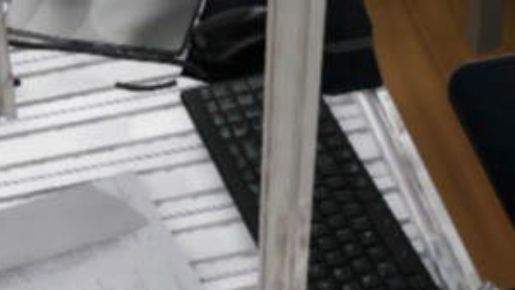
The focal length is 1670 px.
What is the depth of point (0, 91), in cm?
156.6
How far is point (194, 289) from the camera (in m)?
1.410
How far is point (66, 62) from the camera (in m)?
1.635
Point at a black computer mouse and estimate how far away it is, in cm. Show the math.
Position in the image: (212, 36)
Endpoints: (228, 10), (228, 63)
Apparent size = 63 - 10 = 53 px
Actual size ~ 5.2 cm
Depth = focal length * actual size / apparent size = 1670 * 5.2 / 53 = 163.8 cm
